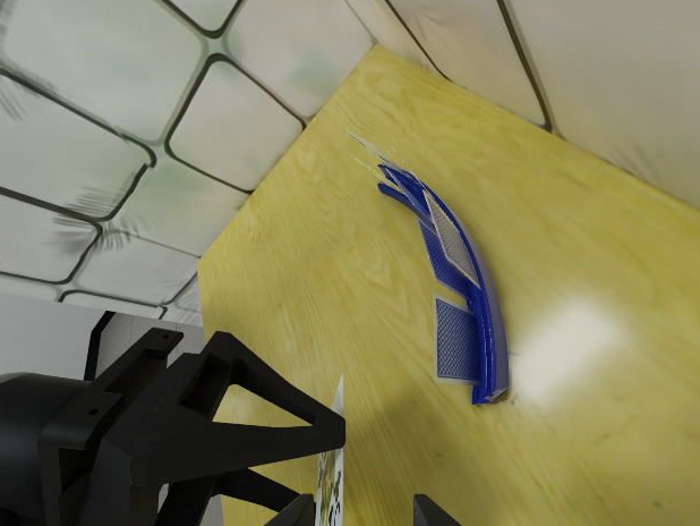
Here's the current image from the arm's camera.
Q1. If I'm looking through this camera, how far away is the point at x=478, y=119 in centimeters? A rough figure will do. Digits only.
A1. 35

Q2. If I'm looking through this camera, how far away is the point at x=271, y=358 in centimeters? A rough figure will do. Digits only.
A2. 45

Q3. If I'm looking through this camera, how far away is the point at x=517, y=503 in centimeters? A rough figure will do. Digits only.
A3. 22

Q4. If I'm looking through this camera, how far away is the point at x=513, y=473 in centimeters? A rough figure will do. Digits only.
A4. 22

